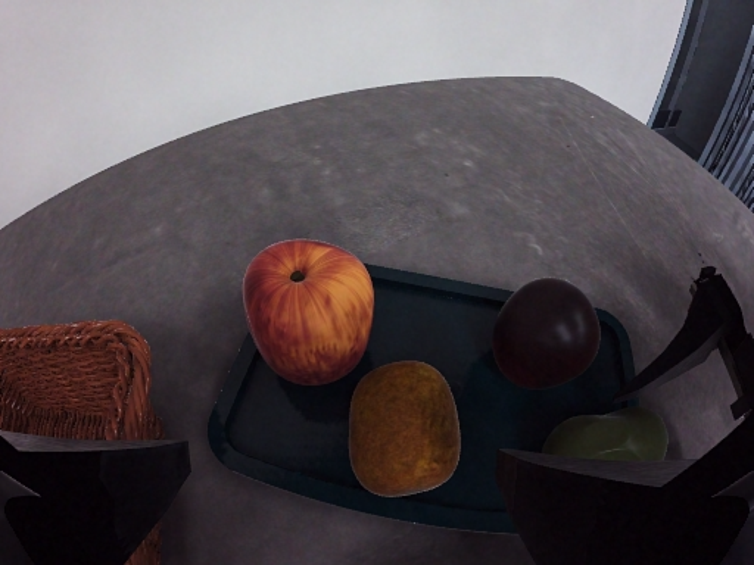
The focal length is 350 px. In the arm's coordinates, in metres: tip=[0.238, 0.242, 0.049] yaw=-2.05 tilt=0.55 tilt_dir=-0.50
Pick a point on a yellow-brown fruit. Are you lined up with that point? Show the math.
Yellow-brown fruit: pixel (390, 408)
Spot straight below the gripper: (355, 497)
Error right in the image ~ 0.017 m
Error up in the image ~ 0.038 m
Image right, in the arm's axes = (cos(yaw), sin(yaw)) = (cos(-2.05), sin(-2.05)) = (-0.461, -0.887)
Image up, in the arm's axes = (-sin(yaw), cos(yaw)) = (0.887, -0.461)
Move = error right * image right + error up * image up = 0.017 * (-0.461, -0.887) + 0.038 * (0.887, -0.461) = (0.026, -0.033) m
Goal = tip + move = (0.238, 0.242) + (0.026, -0.033) = (0.264, 0.209) m
Distance to move = sqrt(0.026**2 + (-0.033)**2) = 0.042 m
Lined up (within 0.02 m)? 0.042 >= 0.02, so no
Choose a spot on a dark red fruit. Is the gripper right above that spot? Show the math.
Dark red fruit: pixel (558, 336)
Spot straight below the gripper: (355, 497)
Error right in the image ~ 0.101 m
Error up in the image ~ 0.065 m
Image right, in the arm's axes = (cos(yaw), sin(yaw)) = (cos(-2.05), sin(-2.05)) = (-0.461, -0.887)
Image up, in the arm's axes = (-sin(yaw), cos(yaw)) = (0.887, -0.461)
Move = error right * image right + error up * image up = 0.101 * (-0.461, -0.887) + 0.065 * (0.887, -0.461) = (0.011, -0.120) m
Goal = tip + move = (0.238, 0.242) + (0.011, -0.120) = (0.249, 0.122) m
Distance to move = sqrt(0.011**2 + (-0.120)**2) = 0.121 m
Lined up (within 0.02 m)? 0.121 >= 0.02, so no
